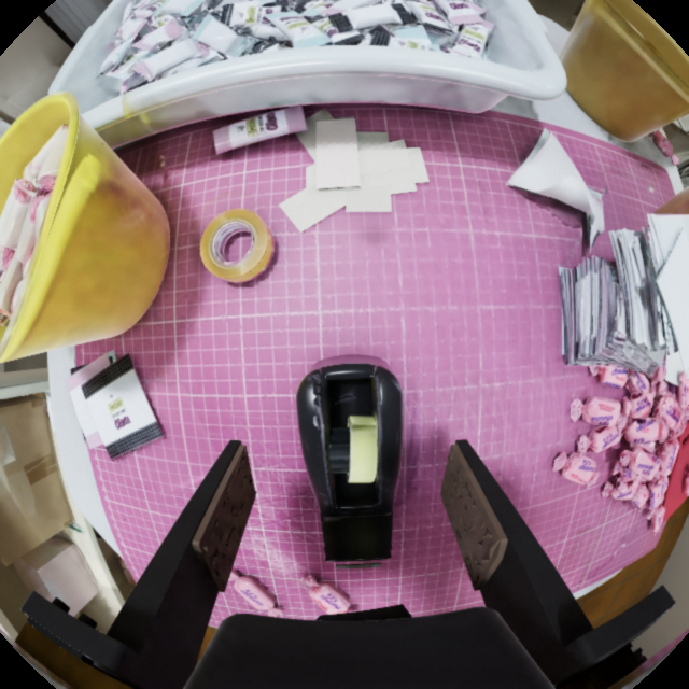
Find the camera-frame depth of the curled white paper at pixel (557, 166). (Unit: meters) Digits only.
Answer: 0.162
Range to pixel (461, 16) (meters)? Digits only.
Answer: 0.130
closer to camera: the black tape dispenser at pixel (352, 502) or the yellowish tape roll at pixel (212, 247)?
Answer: black tape dispenser
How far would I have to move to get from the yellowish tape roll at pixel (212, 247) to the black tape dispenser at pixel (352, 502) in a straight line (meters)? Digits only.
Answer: 0.162
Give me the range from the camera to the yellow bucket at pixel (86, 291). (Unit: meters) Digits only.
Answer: 0.113
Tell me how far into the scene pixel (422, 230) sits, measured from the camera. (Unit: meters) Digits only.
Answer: 0.184
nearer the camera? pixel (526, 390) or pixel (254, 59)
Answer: pixel (254, 59)
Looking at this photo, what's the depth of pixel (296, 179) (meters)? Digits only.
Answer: 0.185
